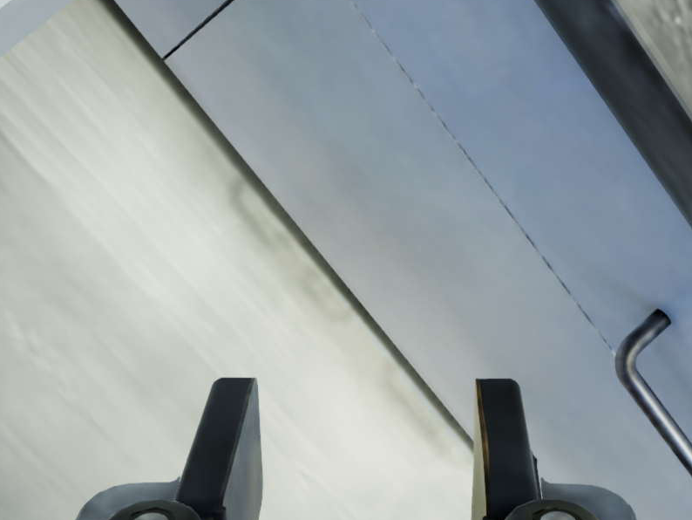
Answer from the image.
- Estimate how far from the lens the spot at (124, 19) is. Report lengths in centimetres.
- 110.2 cm
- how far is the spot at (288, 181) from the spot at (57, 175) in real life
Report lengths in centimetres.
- 27.5 cm
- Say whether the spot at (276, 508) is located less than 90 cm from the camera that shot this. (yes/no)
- no
